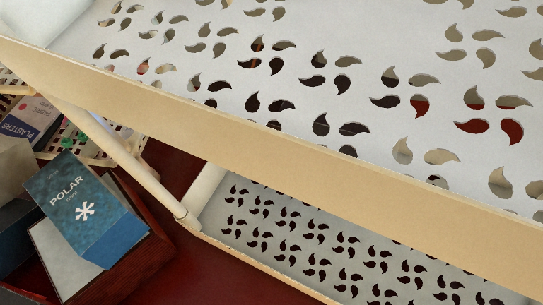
Please, the length of the blue box near (108, 219)?
124 mm
